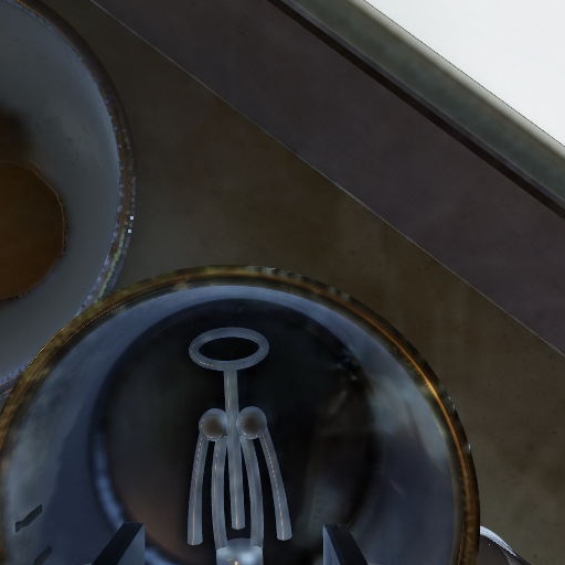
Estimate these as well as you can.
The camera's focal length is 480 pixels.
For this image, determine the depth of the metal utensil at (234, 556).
around 23.0 cm
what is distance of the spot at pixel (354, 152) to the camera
around 24.3 cm
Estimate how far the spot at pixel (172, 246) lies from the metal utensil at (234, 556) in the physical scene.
around 16.9 cm
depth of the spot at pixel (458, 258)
around 26.8 cm
